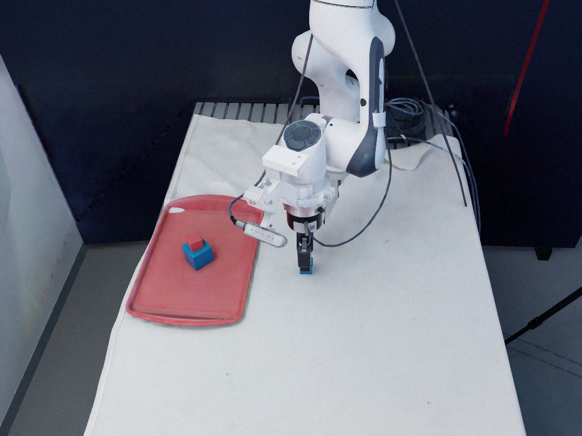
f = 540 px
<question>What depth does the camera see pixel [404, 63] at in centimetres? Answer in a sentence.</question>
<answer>As far as I can tell, pixel [404, 63] is 163cm from the camera.</answer>
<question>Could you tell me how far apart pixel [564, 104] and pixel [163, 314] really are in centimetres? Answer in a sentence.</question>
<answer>In the real scene, pixel [564, 104] and pixel [163, 314] are separated by 137cm, point to point.</answer>
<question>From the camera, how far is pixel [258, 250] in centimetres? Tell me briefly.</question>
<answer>Looking through the camera, pixel [258, 250] is about 130cm away.</answer>
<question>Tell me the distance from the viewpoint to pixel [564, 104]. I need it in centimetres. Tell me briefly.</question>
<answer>The distance from the camera to pixel [564, 104] is 170cm.</answer>
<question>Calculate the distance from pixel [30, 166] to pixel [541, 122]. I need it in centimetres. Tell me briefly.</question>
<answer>From pixel [30, 166] to pixel [541, 122] it is 172cm.</answer>
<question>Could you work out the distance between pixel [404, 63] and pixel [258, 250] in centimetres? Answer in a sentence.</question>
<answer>The actual distance between pixel [404, 63] and pixel [258, 250] is close to 77cm.</answer>
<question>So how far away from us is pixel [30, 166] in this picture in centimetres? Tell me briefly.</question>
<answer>Pixel [30, 166] sits 187cm from the camera.</answer>
